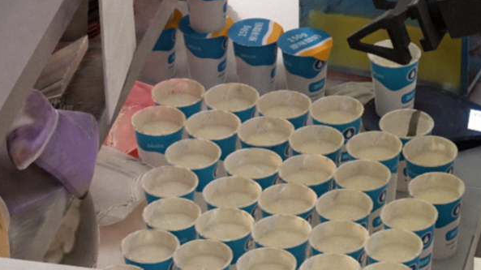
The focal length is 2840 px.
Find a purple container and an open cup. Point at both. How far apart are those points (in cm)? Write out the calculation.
Purple container: pixel (56, 150), depth: about 328.6 cm
Open cup: pixel (397, 241), depth: about 345.2 cm
Difference across the image: about 42.5 cm
Depth difference = 345.2 - 328.6 = 16.6 cm
Straight-line distance = sqrt(difference across the image^2 + depth difference^2) = sqrt(42.5^2 + 16.6^2) = 45.6 cm
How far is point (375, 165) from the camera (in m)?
3.580
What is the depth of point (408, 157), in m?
3.620
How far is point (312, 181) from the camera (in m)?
3.589
